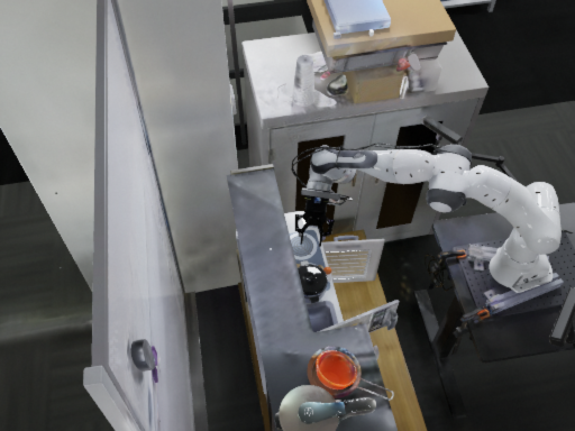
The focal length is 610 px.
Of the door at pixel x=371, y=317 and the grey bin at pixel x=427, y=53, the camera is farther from the grey bin.
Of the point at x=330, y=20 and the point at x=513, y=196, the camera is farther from the point at x=330, y=20.
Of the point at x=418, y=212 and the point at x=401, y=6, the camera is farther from the point at x=418, y=212.
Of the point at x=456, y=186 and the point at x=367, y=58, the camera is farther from the point at x=367, y=58.
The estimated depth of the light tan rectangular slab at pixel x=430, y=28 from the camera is 216 cm.
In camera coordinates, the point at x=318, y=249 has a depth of 219 cm.
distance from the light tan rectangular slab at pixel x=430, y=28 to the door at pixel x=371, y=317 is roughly 109 cm
